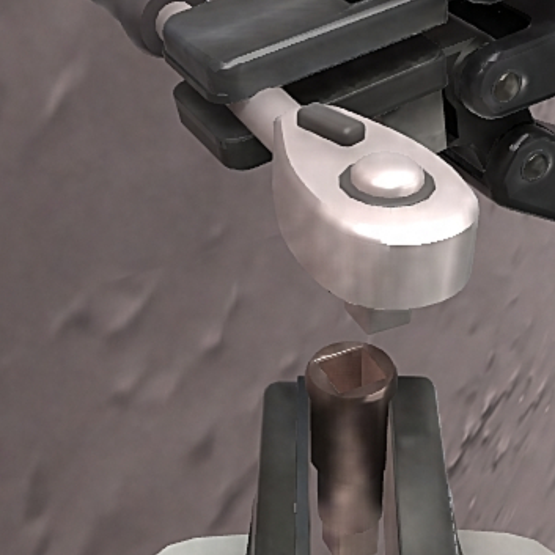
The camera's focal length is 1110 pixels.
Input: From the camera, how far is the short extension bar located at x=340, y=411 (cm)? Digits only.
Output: 13.9
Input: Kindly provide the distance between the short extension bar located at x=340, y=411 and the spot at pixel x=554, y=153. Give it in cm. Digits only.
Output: 6.8
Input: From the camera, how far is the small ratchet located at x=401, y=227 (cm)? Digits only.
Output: 11.8
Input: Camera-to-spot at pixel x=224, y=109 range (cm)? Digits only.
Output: 16.1
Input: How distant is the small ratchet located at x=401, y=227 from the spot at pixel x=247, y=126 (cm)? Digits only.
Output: 4.2
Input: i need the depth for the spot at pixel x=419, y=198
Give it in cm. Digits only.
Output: 12.2
